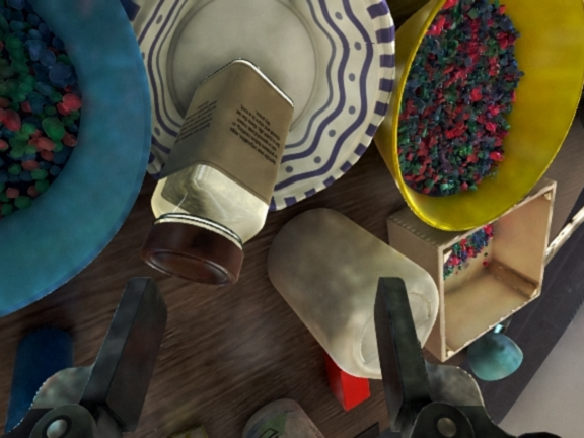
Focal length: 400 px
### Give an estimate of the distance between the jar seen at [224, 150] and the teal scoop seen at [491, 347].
Around 42 cm, point to point.

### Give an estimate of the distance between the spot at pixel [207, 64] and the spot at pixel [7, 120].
Around 10 cm, point to point.

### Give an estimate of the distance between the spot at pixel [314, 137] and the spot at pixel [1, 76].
Around 16 cm, point to point.

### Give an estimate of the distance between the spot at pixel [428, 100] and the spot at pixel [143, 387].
Around 24 cm, point to point.

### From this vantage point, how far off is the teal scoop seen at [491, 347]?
The camera is 46 cm from the teal scoop seen at [491, 347].

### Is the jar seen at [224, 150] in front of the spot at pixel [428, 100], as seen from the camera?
Yes.

